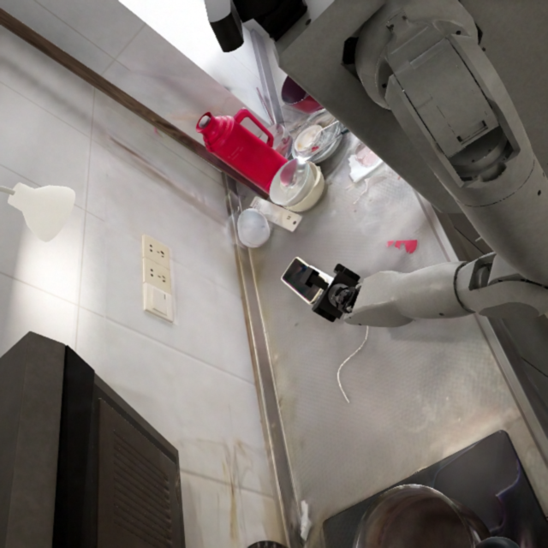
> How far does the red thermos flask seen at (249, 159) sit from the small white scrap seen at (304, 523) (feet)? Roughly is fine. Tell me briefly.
Approximately 3 ft.
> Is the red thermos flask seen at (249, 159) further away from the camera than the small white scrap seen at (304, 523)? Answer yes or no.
yes
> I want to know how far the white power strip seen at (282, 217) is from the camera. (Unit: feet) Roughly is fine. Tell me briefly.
The camera is 6 ft from the white power strip seen at (282, 217).
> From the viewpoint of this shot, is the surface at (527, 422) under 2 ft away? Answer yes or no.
no
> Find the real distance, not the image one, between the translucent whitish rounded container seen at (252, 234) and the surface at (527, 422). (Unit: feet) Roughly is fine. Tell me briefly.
approx 3 ft
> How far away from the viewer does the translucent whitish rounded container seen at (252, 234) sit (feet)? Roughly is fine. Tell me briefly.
Its depth is about 6 ft.
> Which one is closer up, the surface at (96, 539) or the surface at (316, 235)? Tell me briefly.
That's the surface at (96, 539).
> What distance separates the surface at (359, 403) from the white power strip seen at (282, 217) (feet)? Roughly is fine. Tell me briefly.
I'd say 2 ft.
